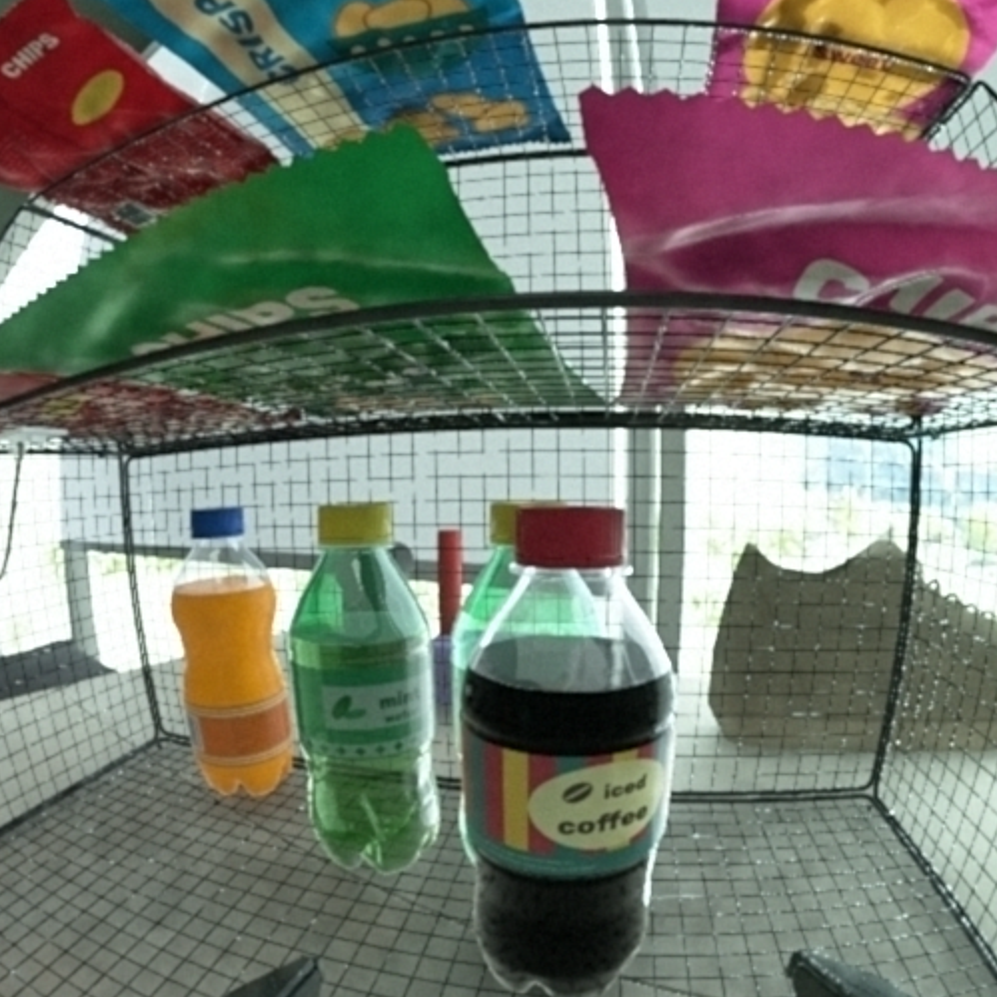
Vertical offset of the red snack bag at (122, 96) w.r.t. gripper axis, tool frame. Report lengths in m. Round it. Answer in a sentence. The red snack bag at (122, 96) is 0.26 m up.
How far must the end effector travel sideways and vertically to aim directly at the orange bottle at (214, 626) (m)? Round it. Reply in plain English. 0.16 m to the left and 0.00 m up in the gripper frame.
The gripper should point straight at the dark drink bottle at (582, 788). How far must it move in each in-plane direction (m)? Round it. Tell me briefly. Approximately 0.01 m to the right and 0.00 m up.
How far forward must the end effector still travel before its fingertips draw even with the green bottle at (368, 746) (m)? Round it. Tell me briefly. Close to 0.14 m.
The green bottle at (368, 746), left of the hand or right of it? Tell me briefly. From what I can see, left.
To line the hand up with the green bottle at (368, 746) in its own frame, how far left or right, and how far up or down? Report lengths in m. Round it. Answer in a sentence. The in-plane displacement from the gripper axis to the green bottle at (368, 746) amounts to 0.07 m to the left and 0.03 m down.
